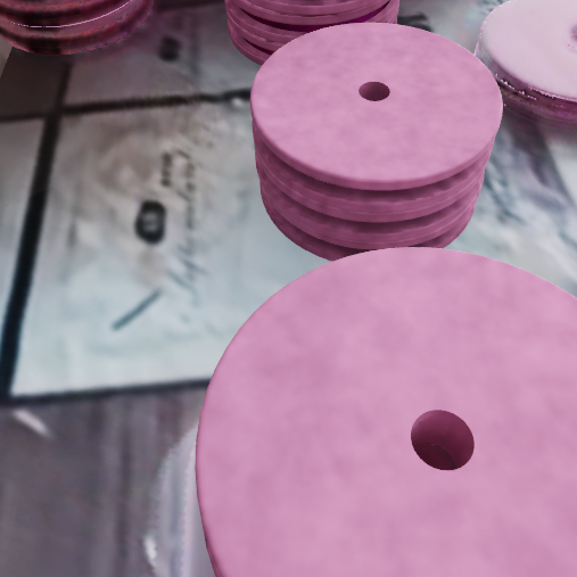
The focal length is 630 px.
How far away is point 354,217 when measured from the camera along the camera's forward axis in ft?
0.693

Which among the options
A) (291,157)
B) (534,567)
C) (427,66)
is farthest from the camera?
(427,66)

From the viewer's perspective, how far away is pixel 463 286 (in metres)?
0.133

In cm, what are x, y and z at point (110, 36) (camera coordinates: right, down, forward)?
(-9.2, -13.1, 31.7)

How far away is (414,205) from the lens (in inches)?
8.12

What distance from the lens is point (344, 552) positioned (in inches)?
4.12

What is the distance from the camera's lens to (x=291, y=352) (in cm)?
12.5

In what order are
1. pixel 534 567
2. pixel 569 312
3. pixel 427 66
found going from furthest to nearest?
pixel 427 66 → pixel 569 312 → pixel 534 567

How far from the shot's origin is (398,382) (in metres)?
0.121

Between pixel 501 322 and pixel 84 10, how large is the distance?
26.7cm

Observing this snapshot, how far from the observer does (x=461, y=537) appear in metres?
0.106

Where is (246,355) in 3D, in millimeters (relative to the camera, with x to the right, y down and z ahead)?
(-8, 13, 125)

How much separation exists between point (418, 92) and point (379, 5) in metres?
0.089

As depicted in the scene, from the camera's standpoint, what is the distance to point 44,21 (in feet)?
0.983

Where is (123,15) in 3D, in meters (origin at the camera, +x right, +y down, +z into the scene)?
(-0.085, -0.141, 0.315)

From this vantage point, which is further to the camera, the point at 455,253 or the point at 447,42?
the point at 447,42

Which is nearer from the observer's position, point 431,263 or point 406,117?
point 431,263

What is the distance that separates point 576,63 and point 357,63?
0.113m

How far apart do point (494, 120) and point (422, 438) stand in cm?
12.5

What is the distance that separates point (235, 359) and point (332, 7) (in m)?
0.203

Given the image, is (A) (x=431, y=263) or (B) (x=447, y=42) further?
(B) (x=447, y=42)

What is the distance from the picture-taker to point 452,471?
0.366 ft

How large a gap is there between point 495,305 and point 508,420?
0.025 metres
